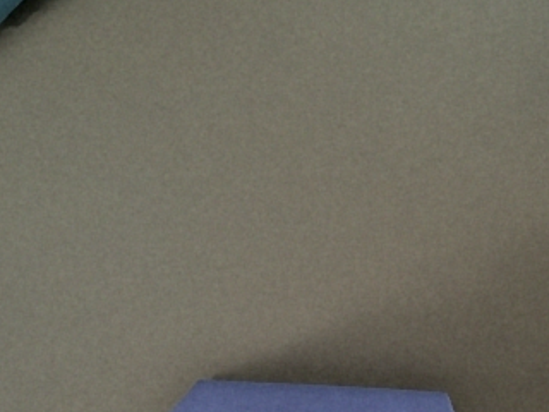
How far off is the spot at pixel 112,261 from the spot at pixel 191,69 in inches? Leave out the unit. 1.9
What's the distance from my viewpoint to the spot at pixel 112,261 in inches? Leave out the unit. 9.4
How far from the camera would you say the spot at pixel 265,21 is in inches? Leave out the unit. 9.2
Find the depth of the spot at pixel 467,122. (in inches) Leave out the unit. 9.0
